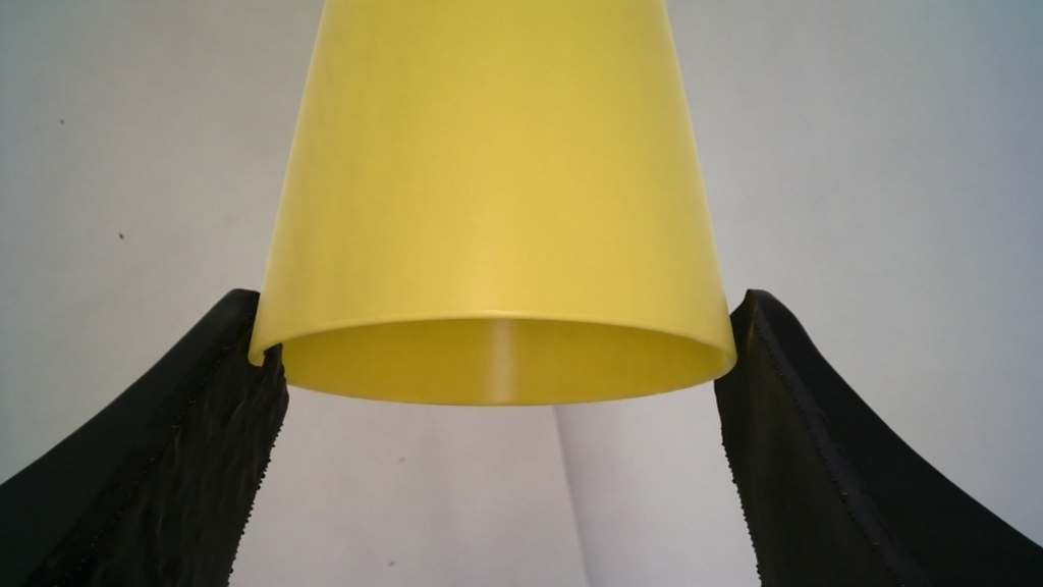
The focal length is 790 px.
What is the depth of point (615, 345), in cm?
15.4
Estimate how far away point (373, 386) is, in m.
0.15
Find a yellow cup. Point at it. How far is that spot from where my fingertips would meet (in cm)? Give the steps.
Where the fingertips would meet: pixel (493, 341), depth ≈ 13.1 cm
Yellow cup: pixel (510, 211), depth ≈ 9.5 cm
Ahead = object depth - fingertip depth = 9.5 - 13.1 = -3.6 cm
Right of the fingertips ≈ 0.3 cm
Down from the fingertips ≈ -1.8 cm
Straight-line distance = √(ahead² + right² + down²) = √((-3.6)² + 0.3² + (-1.8)²) = 4.0 cm
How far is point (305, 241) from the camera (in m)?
0.10
